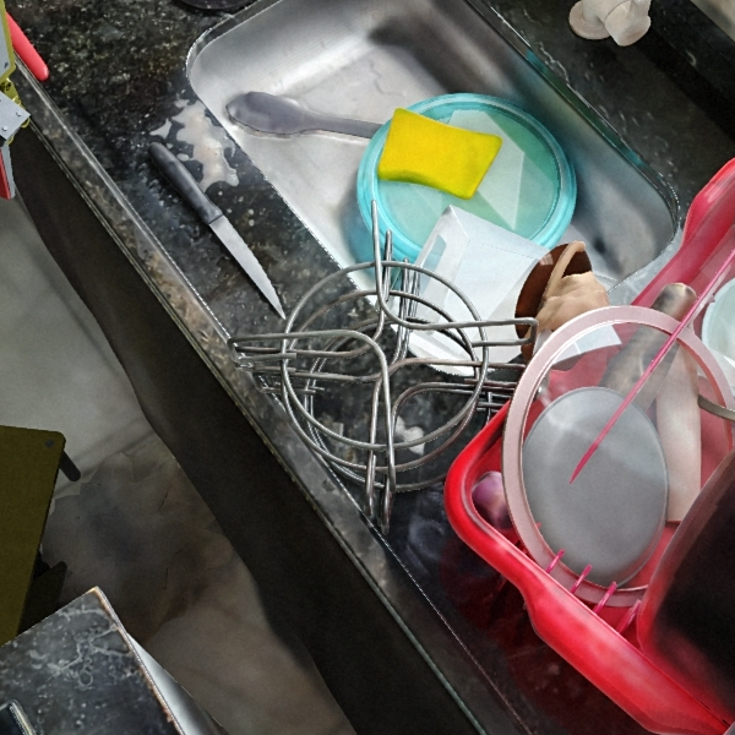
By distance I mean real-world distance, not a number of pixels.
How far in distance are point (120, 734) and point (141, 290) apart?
0.47 metres

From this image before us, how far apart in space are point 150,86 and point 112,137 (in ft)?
0.22

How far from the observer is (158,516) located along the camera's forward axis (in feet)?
6.35

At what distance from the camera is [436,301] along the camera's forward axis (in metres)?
1.10

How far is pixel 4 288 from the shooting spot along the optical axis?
6.983ft

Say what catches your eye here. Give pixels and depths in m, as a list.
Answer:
- red dish rack (613, 638): 0.829 m
- black handled knife (167, 158): 1.127 m
- yellow sponge (426, 142): 1.214 m
- metal wire rack (370, 466): 0.871 m

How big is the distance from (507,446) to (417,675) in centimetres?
30.2

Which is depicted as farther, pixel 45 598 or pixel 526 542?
pixel 45 598

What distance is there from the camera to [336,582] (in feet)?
3.83

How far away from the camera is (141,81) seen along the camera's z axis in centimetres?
117.8

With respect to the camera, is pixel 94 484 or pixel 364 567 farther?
pixel 94 484

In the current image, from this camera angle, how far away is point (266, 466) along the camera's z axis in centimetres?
115.1

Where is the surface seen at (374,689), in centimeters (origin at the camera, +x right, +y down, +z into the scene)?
(0.7, 35.4, 134.3)

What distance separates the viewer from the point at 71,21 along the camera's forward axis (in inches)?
47.72

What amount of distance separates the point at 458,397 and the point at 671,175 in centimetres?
29.6

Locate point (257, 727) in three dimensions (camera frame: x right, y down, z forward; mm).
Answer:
(-163, 534, 1813)

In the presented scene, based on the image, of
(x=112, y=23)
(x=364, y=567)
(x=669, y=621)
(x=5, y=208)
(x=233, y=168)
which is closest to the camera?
(x=669, y=621)

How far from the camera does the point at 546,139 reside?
48.17 inches
